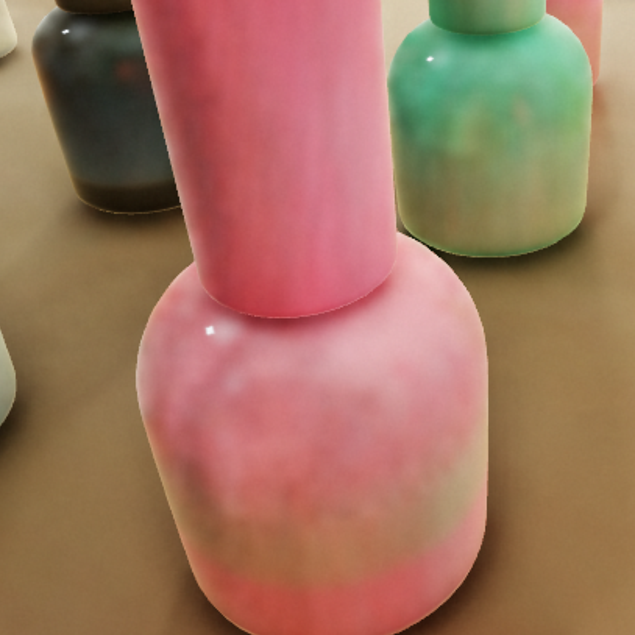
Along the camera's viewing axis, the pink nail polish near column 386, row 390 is 2.7 in out.
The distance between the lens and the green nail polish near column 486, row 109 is 4.7 in.
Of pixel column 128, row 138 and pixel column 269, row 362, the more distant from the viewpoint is pixel column 128, row 138.
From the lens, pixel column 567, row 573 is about 3.5 in away.
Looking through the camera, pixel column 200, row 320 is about 2.9 in away.
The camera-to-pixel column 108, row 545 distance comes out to 3.9 in.
